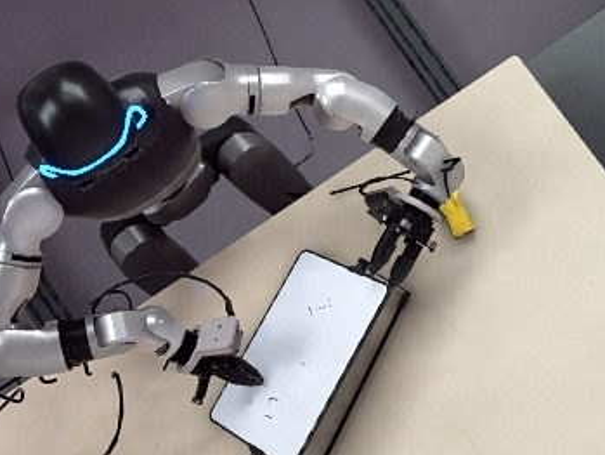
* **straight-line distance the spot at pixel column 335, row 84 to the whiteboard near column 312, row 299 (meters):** 0.33
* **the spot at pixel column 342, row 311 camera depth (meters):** 1.57
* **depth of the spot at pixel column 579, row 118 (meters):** 1.79
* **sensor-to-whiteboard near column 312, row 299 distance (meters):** 1.62
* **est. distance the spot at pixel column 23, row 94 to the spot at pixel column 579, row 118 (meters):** 0.92
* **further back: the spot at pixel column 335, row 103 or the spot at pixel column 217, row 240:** spot at pixel column 217, row 240
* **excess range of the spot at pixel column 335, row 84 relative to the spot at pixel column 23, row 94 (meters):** 0.21
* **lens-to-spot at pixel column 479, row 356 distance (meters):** 1.61
